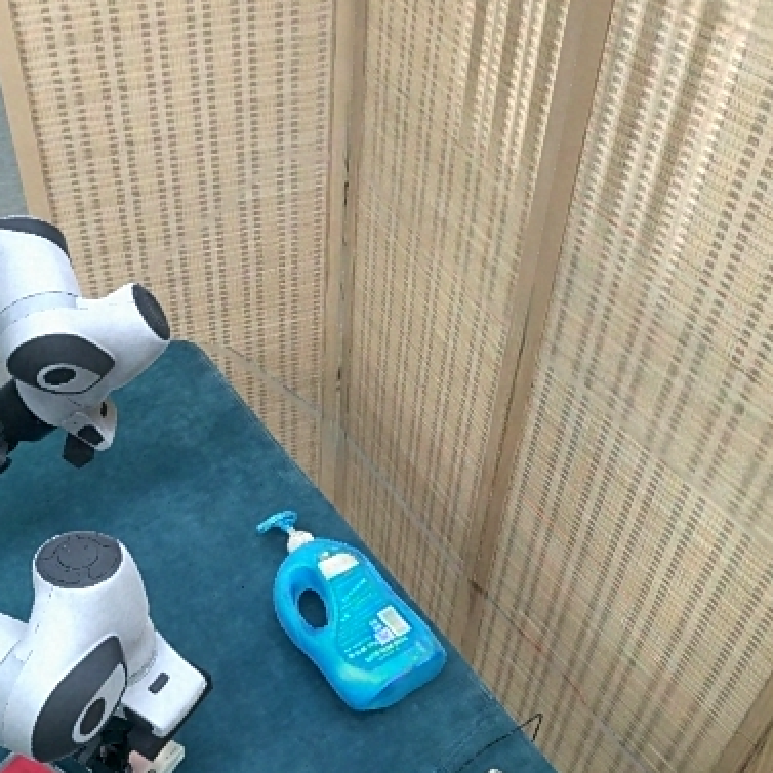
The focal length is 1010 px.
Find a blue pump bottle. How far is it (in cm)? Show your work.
Pixel: (372, 659)
Edge pixels: (291, 553), (410, 692)
Span in pixels = sqrt((410 - 291)^2 + (692 - 553)^2) = 183 px
Physical span ≈ 22.0 cm
Distance from the camera = focal length * physical span / span in pixels = 1010 * 22.0 / 183 = 121.4 cm
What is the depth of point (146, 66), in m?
1.397
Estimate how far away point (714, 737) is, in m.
1.292
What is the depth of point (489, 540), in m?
1.561
